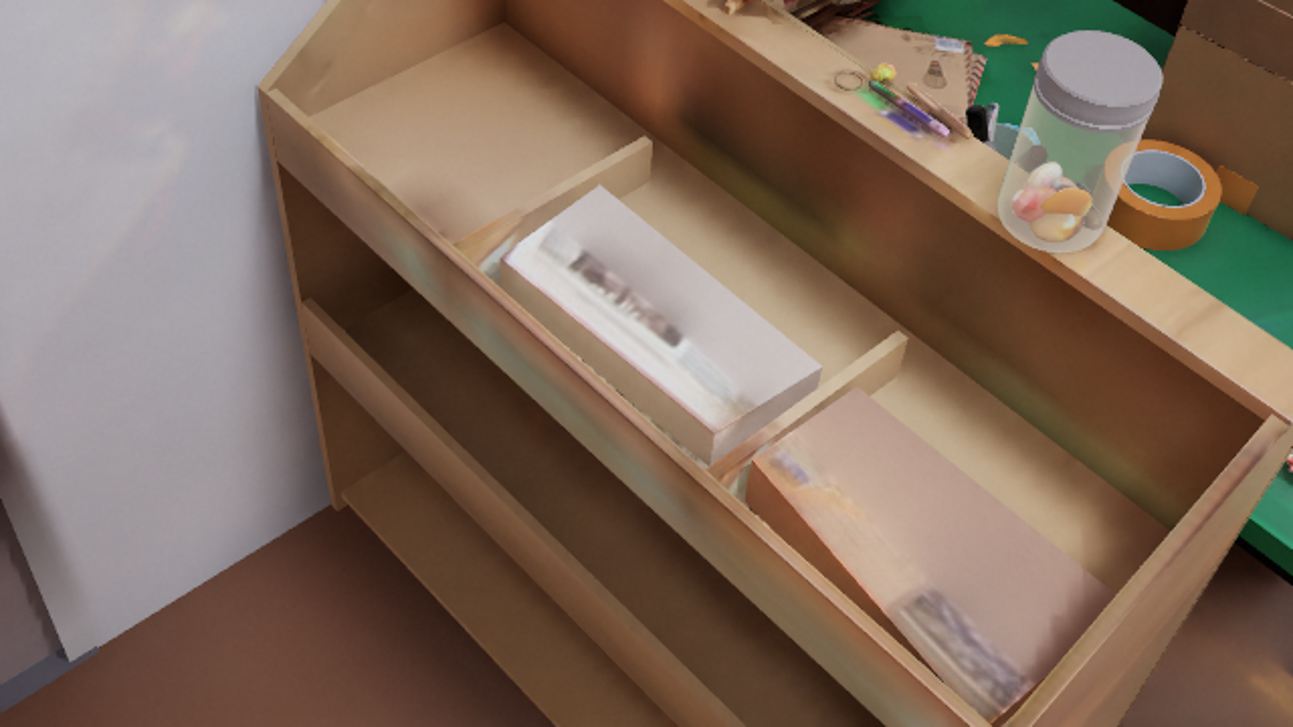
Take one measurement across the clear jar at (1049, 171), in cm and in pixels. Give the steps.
Physical size ~ 8.3 cm
Edge pixels: (1010, 159), (1117, 193)
Size in the image = sqrt((1117 - 1010)**2 + (193 - 159)**2) = 112 px
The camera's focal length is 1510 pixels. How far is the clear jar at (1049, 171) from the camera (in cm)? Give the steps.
Distance = focal length * physical size / size in the image = 1510 * 8.3 / 112 = 111.9 cm
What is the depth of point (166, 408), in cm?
171.1
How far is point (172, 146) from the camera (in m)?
1.485
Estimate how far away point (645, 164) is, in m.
1.506
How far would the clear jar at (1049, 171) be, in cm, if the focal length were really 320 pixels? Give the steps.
Distance = focal length * physical size / size in the image = 320 * 8.3 / 112 = 23.7 cm
